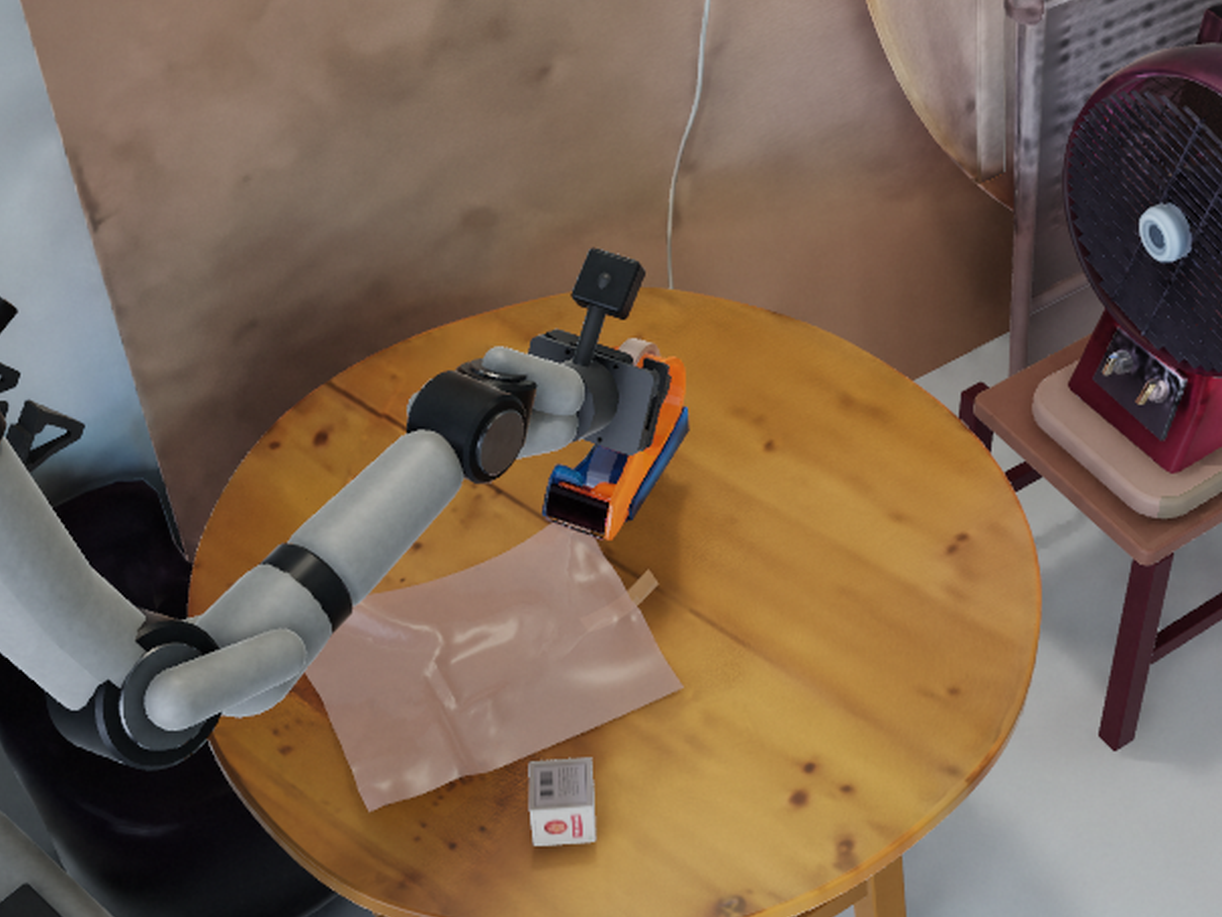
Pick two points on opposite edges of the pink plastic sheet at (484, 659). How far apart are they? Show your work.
Physical size ≈ 24.3 cm
Edges: (332, 724), (629, 599)
Size in pixels = √((629 − 332)² + (724 − 599)²) = 322 px
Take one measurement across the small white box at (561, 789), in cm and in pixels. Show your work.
Physical size ≈ 5.9 cm
Edges: (560, 759), (564, 843)
Size in pixels = √((564 − 560)² + (843 − 759)²) = 84 px
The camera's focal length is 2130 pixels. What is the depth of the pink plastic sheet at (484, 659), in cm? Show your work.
Distance = focal length × physical size / size in pixels = 2130 × 24.3 / 322 = 160.7 cm
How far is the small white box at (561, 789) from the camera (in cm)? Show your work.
Distance = focal length × physical size / size in pixels = 2130 × 5.9 / 84 = 149.6 cm
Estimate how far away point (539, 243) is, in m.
2.169
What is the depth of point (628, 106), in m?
2.148
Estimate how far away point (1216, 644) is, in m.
2.337
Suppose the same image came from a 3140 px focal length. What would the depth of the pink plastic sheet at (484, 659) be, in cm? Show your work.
Distance = focal length × physical size / size in pixels = 3140 × 24.3 / 322 = 237.0 cm
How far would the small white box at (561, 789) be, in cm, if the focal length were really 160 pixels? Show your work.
Distance = focal length × physical size / size in pixels = 160 × 5.9 / 84 = 11.2 cm
